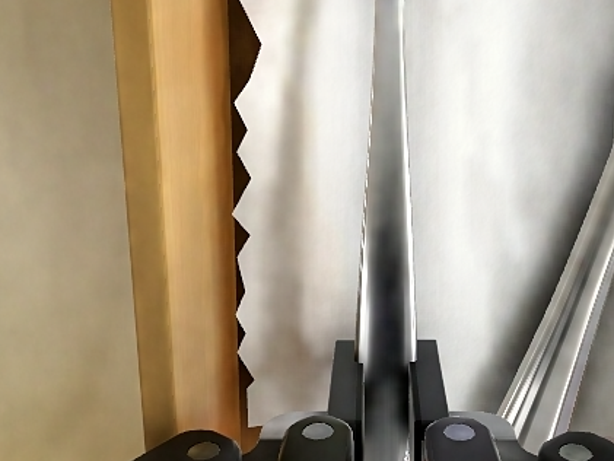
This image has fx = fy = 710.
Q1. How far into the scene is pixel x=362, y=199, counting from the camera?
[a] 168 millimeters
[b] 367 millimeters
[c] 799 millimeters
A1. a

Q2. Q: distance between pixel x=362, y=199 and the fork at x=391, y=274?
[a] 29 millimeters
[b] 41 millimeters
A2. a

Q3. Measured from the camera, is the fork at x=391, y=274 farther than pixel x=96, y=342?
[a] Yes
[b] No
A3. b

Q4. What's the straight distance from pixel x=394, y=301 over to pixel x=382, y=187?
[a] 46 millimeters
[b] 24 millimeters
A4. b

